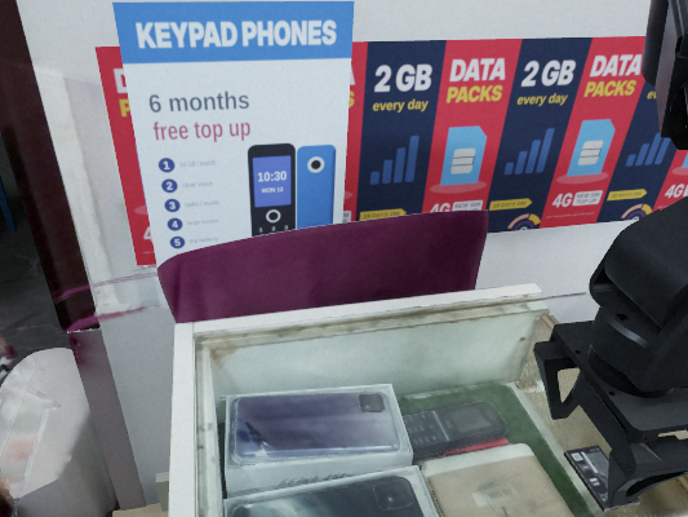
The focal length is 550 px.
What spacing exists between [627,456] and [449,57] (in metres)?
0.742

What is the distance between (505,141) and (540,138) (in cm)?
7.3

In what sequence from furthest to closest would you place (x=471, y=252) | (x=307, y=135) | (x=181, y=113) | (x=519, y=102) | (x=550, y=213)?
(x=550, y=213) → (x=519, y=102) → (x=307, y=135) → (x=181, y=113) → (x=471, y=252)

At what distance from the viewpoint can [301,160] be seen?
38.33 inches

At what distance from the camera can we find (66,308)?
101.8 cm

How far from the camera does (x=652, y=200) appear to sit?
4.041 feet

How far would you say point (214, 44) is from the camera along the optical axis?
0.833 m

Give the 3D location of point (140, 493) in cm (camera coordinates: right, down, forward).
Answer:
(-51.0, 58.6, 136.0)

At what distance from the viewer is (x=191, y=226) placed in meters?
0.992

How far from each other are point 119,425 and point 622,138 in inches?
48.33

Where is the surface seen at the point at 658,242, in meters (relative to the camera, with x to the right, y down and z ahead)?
(0.190, -0.010, 0.340)

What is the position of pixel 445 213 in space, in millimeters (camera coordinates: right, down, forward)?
(122, -54, 665)

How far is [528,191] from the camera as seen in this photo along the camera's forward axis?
3.725ft

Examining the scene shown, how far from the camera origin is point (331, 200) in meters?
1.033

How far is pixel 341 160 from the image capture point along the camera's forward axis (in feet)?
3.257

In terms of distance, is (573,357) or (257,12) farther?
(257,12)

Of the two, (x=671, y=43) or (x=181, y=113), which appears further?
(x=181, y=113)

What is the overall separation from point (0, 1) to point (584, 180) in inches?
41.97

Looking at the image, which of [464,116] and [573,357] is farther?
[464,116]

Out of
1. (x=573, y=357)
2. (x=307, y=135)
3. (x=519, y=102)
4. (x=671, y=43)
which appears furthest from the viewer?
(x=519, y=102)

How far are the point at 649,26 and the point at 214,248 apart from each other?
1.550 feet

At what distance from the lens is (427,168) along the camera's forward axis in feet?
3.435

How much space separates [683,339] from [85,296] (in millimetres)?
967
